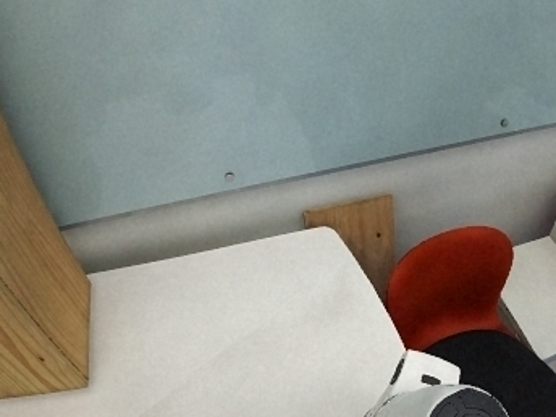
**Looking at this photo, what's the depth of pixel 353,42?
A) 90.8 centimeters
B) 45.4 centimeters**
A

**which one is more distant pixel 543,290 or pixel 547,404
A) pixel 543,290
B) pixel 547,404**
A

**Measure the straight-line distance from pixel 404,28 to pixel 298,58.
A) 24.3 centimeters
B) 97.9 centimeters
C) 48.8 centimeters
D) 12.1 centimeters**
A

